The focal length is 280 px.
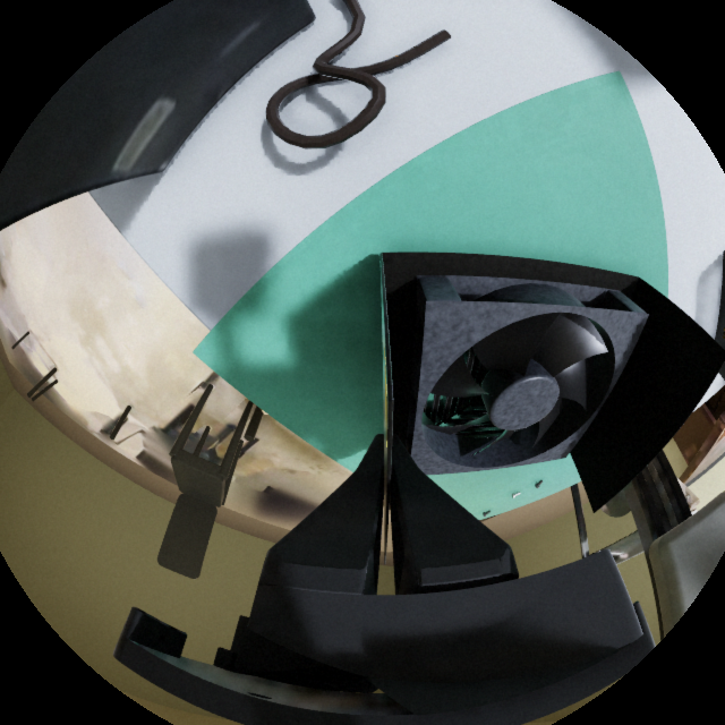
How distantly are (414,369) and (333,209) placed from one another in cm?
8.8

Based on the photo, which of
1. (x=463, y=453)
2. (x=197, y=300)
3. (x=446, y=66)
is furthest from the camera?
(x=463, y=453)

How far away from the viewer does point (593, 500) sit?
13.4cm

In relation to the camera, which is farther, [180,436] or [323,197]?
[180,436]

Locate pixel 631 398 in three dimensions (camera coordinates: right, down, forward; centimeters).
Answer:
(15.9, 2.1, 11.1)

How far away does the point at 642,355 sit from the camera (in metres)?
0.102

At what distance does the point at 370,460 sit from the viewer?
0.086 metres

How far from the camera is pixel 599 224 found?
0.307 ft

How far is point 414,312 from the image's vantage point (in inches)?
4.94

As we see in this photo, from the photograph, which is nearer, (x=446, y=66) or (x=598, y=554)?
(x=598, y=554)

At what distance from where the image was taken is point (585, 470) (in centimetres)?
15.0

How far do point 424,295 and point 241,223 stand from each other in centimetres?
8.8

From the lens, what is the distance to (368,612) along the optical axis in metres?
0.032

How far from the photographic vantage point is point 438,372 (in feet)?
0.372

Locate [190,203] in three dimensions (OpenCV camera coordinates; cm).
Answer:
(-8.2, -7.6, 10.2)

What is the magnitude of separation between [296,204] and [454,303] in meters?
0.078

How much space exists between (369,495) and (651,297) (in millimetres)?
170

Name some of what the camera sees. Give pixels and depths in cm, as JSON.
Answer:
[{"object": "dark cable", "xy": [370, 113], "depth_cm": 6.1}, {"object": "black computer component", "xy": [527, 326], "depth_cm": 10.7}]
